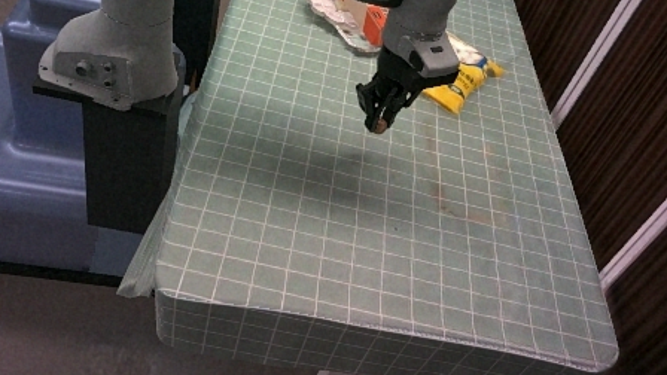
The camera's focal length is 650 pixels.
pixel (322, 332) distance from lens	0.923 m.
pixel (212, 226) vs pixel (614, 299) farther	Pixel (614, 299).
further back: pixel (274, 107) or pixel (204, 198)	Pixel (274, 107).
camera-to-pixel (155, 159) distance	1.175 m.
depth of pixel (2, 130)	1.452 m.
